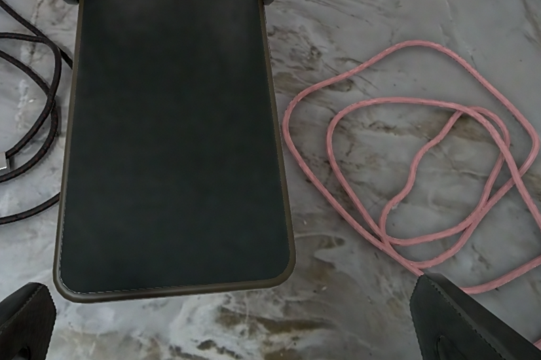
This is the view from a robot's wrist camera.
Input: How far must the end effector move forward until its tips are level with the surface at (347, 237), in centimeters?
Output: 11.3 centimeters
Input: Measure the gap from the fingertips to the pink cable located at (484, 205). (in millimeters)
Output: 223 millimeters
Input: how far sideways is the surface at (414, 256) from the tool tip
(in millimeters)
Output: 112 millimeters to the right
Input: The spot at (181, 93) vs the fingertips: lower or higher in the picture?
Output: higher
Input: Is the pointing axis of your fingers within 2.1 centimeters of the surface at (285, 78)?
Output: no
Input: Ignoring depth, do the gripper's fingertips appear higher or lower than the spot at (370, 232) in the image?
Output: lower
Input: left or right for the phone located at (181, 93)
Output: left
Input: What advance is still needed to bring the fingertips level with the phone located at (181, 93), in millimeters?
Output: 71 millimeters
